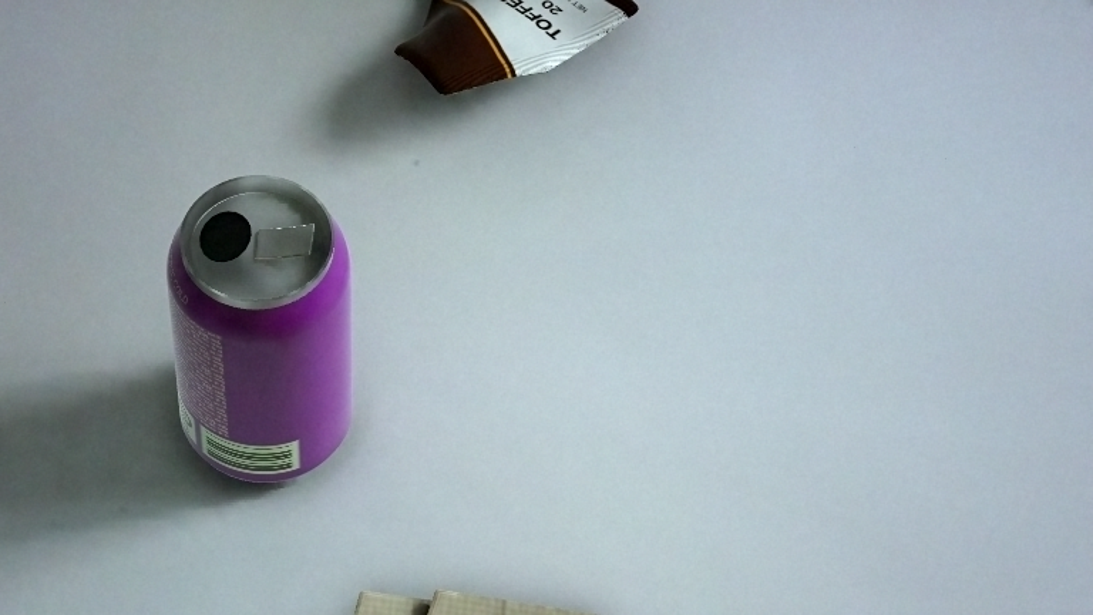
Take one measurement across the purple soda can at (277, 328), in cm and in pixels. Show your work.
Real size ≈ 6.4 cm
Edges: (172, 330), (351, 327)
Size in pixels = √((351 − 172)² + (330 − 327)²) = 179 px
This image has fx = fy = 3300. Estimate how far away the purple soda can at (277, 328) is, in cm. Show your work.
Distance = focal length × real size ÷ size in pixels = 3300 × 6.4 ÷ 179 = 118.0 cm
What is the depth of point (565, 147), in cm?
134.5
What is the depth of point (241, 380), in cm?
118.4
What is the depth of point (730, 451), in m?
1.269
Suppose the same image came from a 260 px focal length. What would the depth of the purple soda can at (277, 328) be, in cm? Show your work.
Distance = focal length × real size ÷ size in pixels = 260 × 6.4 ÷ 179 = 9.3 cm
